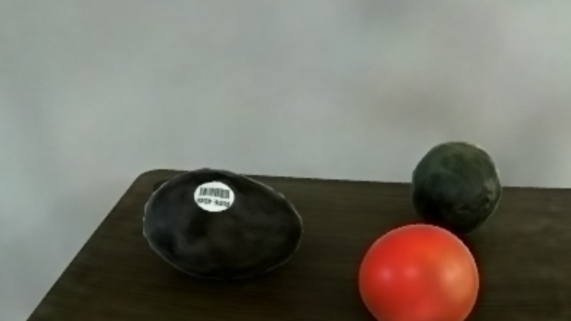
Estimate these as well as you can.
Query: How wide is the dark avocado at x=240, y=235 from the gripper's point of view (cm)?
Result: 6.3 centimetres
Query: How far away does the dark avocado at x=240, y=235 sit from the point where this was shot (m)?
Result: 0.264 metres
